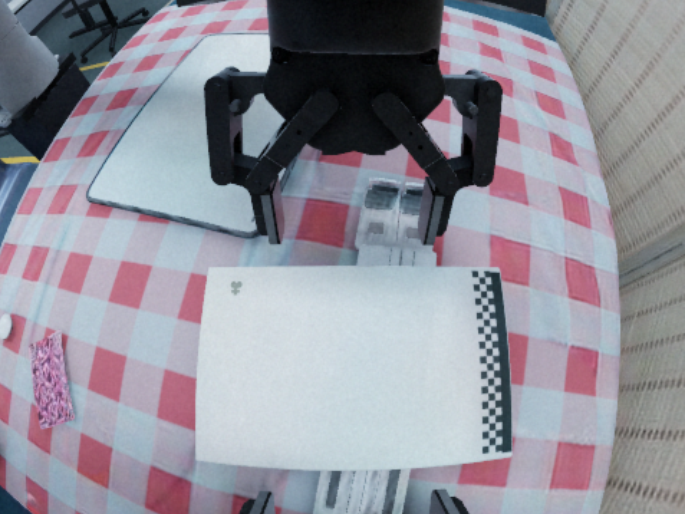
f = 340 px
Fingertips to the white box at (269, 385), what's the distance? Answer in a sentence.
The white box at (269, 385) lies roughly 8.1 centimetres from the fingertips.
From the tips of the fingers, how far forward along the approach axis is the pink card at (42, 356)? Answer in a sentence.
In the pointing direction, the distance still to close between the jaws and the pink card at (42, 356) is 7.8 centimetres.
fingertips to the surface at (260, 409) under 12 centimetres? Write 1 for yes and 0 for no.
1
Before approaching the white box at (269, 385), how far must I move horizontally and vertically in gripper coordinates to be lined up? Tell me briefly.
Go 4.7 centimetres left and 6.4 centimetres up.
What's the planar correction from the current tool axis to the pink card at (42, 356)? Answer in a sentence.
Aligning the claw with the pink card at (42, 356) in the gripper's frame takes 30.5 centimetres left and 5.6 centimetres up.
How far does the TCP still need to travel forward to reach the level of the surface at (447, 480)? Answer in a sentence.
Depth-wise, along the approach, the surface at (447, 480) lies in front of the fingers by 5.4 centimetres.
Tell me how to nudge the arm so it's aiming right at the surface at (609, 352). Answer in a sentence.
Getting the TCP in line with the surface at (609, 352) takes 23.9 centimetres right and 6.5 centimetres up.
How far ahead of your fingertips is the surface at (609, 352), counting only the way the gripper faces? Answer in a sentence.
The surface at (609, 352) lies ahead of the gripper tips, along the gripper axis, by 7.5 centimetres.
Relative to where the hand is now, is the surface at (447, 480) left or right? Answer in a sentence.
Horizontally, the surface at (447, 480) is offset from the gripper to the right.
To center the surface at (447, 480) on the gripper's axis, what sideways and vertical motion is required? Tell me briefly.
Move 7.2 centimetres right and 2.1 centimetres down.
